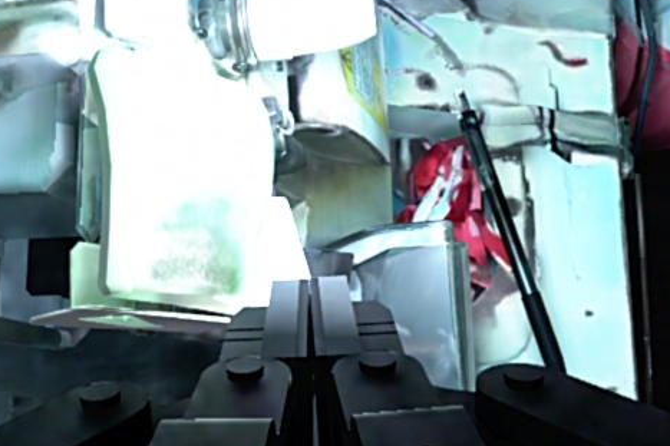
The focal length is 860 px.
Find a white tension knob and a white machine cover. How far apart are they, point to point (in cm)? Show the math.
White tension knob: pixel (276, 36), depth ≈ 21.9 cm
White machine cover: pixel (182, 201), depth ≈ 18.6 cm
Gap in the image plane ≈ 4.7 cm
Depth gap = 21.9 - 18.6 = 3.3 cm
Straight-line distance = sqrt(gap in the image plane^2 + depth gap^2) = sqrt(4.7^2 + 3.3^2) = 5.7 cm
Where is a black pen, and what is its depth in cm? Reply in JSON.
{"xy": [475, 148], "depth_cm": 38.9}
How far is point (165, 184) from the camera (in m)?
0.182
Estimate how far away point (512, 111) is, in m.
0.390
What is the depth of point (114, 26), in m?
0.209
